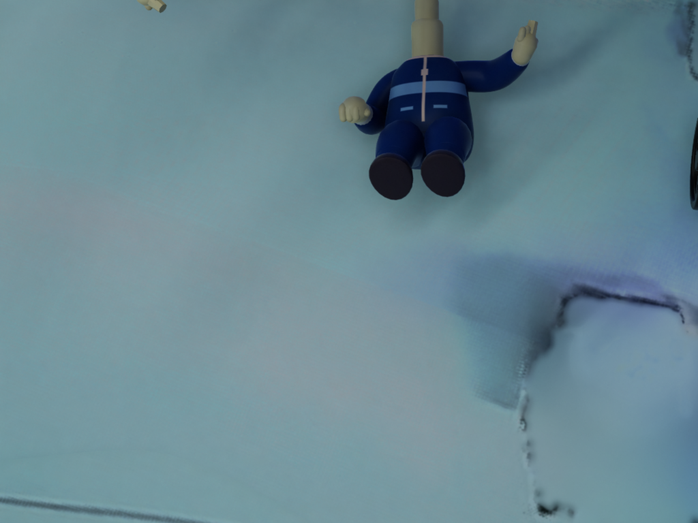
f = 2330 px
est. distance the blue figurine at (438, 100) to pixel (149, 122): 3.1 inches.
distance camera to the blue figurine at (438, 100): 23.7 inches.
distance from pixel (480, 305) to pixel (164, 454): 3.5 inches.
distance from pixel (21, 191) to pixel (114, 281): 1.4 inches.
